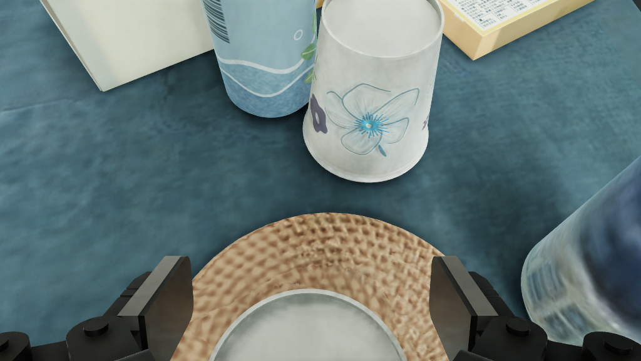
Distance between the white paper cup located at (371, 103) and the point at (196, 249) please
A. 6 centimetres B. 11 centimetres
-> B
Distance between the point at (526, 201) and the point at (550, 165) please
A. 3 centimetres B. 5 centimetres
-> A
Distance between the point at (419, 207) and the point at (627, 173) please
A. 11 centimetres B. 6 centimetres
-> A
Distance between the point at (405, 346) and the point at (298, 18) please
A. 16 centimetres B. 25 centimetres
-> A
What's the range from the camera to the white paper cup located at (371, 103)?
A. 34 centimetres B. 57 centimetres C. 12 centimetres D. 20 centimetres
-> D
